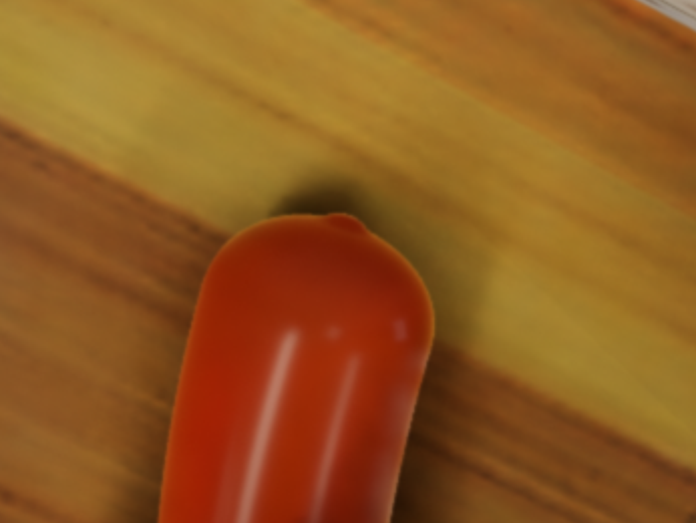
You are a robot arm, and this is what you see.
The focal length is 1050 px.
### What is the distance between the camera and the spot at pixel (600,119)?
5.1 in

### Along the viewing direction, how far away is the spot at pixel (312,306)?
4.2 in

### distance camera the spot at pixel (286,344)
4.2 in

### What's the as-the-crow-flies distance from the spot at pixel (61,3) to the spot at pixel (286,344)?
1.9 in

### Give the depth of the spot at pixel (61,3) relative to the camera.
4.8 in

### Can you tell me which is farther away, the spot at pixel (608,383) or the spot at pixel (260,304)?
the spot at pixel (608,383)

